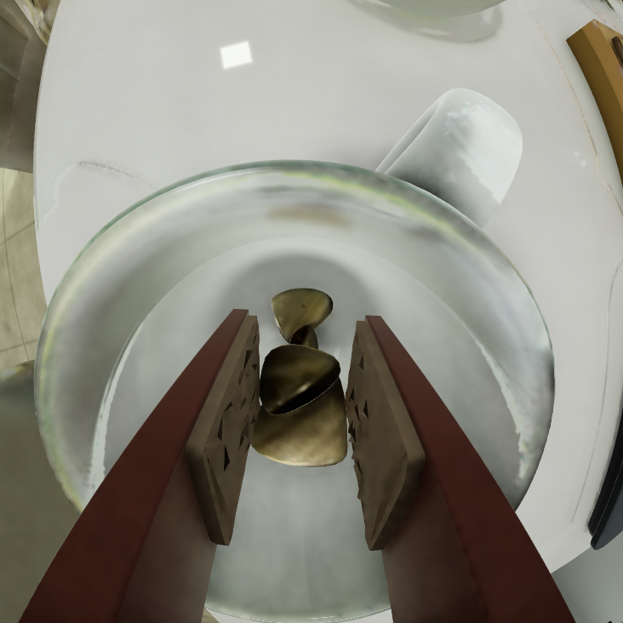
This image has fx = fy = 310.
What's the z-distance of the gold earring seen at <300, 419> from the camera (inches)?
2.7 inches, roughly.

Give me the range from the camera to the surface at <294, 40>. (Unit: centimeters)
The camera is 11.5 centimeters from the surface at <294, 40>.

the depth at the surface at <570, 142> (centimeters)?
The camera is 12.4 centimeters from the surface at <570, 142>.

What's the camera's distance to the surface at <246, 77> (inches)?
Close to 4.7 inches.

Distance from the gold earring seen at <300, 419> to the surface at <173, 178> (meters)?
Around 0.122 meters.

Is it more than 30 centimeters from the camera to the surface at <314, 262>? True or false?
False.

